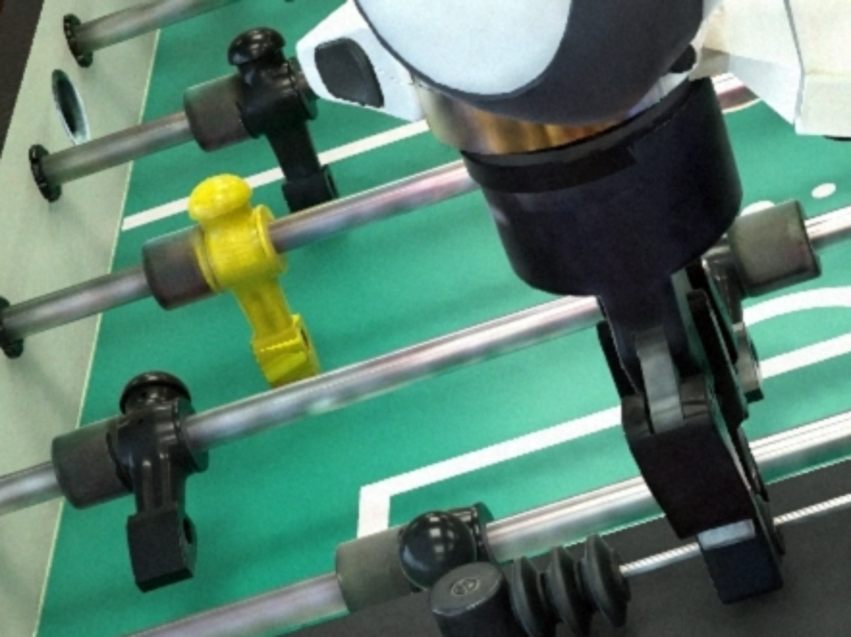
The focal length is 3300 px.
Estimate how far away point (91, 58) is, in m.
1.769
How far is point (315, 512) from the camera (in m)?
1.436
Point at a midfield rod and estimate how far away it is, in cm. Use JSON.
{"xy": [274, 95], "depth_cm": 160.4}
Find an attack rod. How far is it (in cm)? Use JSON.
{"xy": [182, 273], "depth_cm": 148.3}
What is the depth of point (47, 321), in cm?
150.1
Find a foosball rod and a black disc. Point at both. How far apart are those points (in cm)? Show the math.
Foosball rod: at (400, 547), depth ~ 120.0 cm
Black disc: at (610, 595), depth ~ 105.9 cm
Gap across the image ~ 8.0 cm
Depth gap = 120.0 - 105.9 = 14.1 cm
Distance = sqrt(gap across the image**2 + depth gap**2) = sqrt(8.0**2 + 14.1**2) = 16.2 cm
